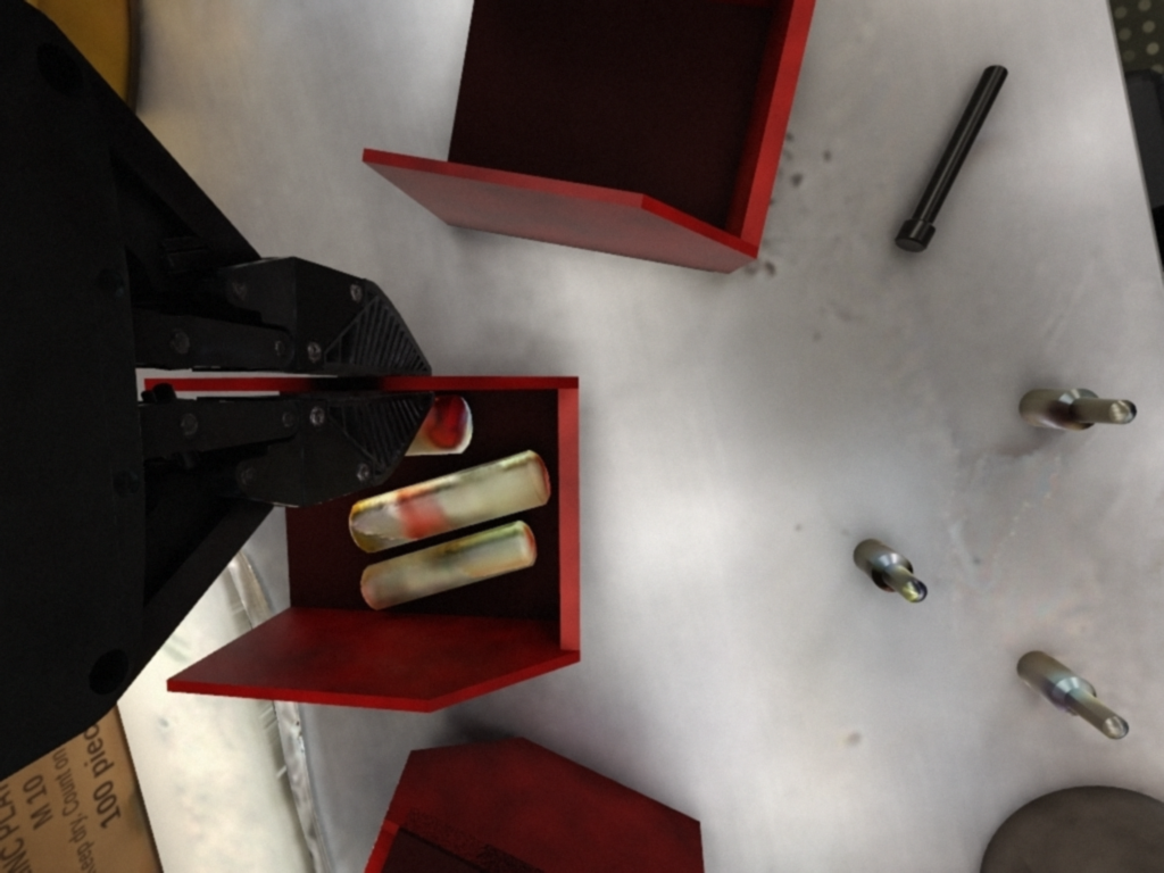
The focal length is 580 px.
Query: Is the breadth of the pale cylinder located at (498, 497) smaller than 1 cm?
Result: no
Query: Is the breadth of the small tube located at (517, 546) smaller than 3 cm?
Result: yes
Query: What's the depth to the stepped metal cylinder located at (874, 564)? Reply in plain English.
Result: The stepped metal cylinder located at (874, 564) sits 22.0 cm from the camera.
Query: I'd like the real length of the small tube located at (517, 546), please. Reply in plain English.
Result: Based on the photo, the length of the small tube located at (517, 546) is estimated at 7.0 cm.
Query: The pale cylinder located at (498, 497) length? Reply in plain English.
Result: Taking its longest dimension, the pale cylinder located at (498, 497) measures about 7.7 cm.
